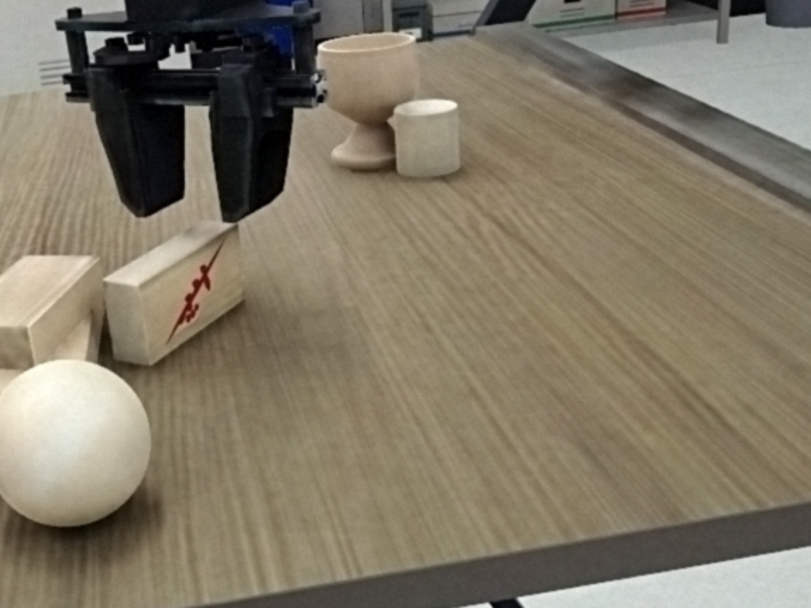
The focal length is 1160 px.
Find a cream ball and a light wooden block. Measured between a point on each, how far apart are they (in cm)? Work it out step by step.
Cream ball: pixel (62, 414), depth ≈ 27.1 cm
Light wooden block: pixel (179, 304), depth ≈ 38.6 cm
Gap across the image ≈ 3.5 cm
Depth gap = 38.6 − 27.1 = 11.5 cm
Distance = √(gap across the image² + depth gap²) = √(3.5² + 11.5²) = 12.0 cm
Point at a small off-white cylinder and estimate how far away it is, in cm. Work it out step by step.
Position in the image: (418, 151)
Edge pixels: (425, 100), (427, 177)
Apparent span = √((427 − 425)² + (177 − 100)²) = 77 px
Real span ≈ 3.8 cm
Distance = focal length × real span ÷ apparent span = 1160 × 3.8 ÷ 77 = 57.2 cm
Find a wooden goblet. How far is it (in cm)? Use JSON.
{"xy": [391, 81], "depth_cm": 54.0}
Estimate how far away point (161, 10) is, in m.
0.366
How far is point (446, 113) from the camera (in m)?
0.529
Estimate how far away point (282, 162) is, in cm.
38.7
